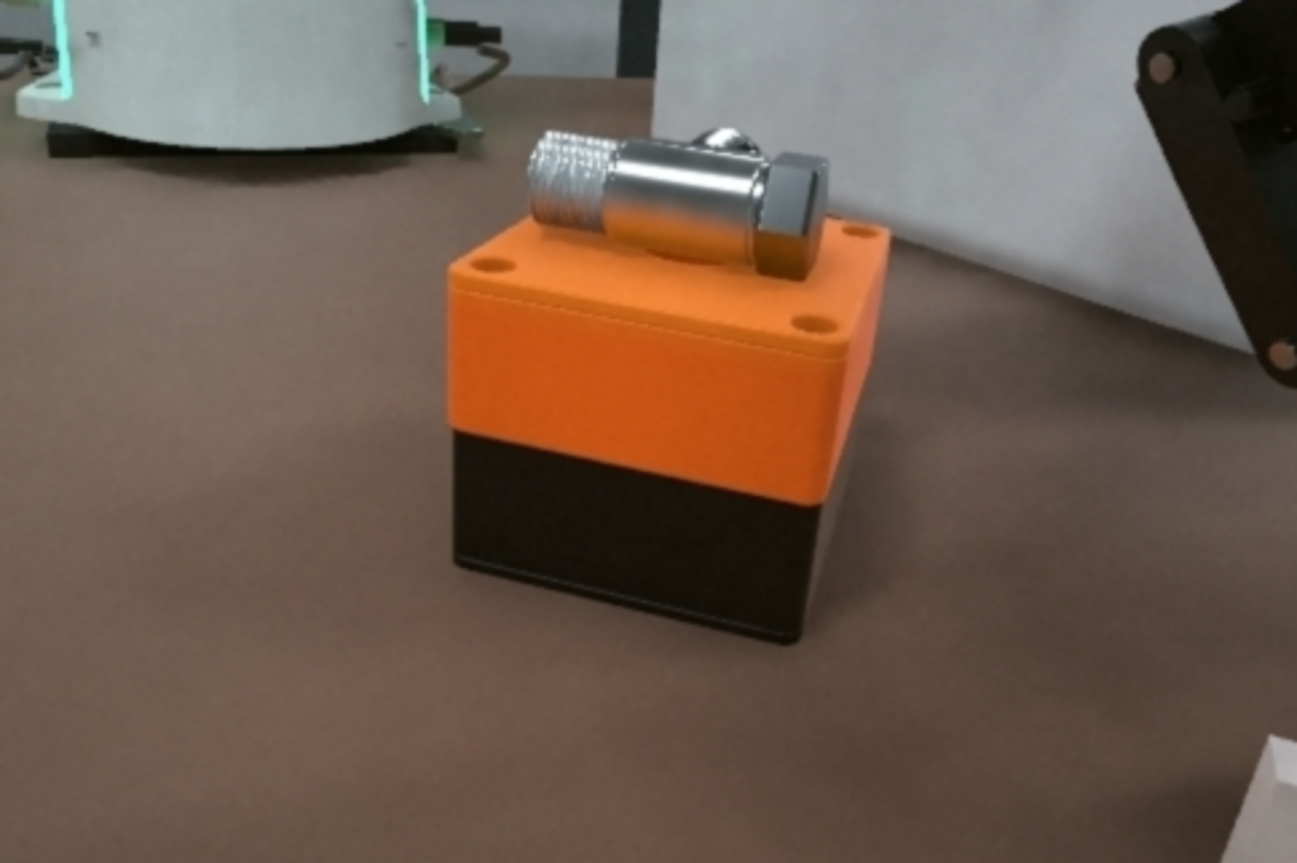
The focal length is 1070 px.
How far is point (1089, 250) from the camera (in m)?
0.40
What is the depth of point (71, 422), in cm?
25.6
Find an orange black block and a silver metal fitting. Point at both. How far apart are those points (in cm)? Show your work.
Orange black block: at (687, 432), depth ~ 19.3 cm
Silver metal fitting: at (748, 202), depth ~ 19.8 cm
Gap in the image plane ~ 4.4 cm
Depth gap = 19.8 - 19.3 = 0.5 cm
Straight-line distance = sqrt(gap in the image plane**2 + depth gap**2) = sqrt(4.4**2 + 0.5**2) = 4.4 cm
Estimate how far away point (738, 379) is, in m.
0.19
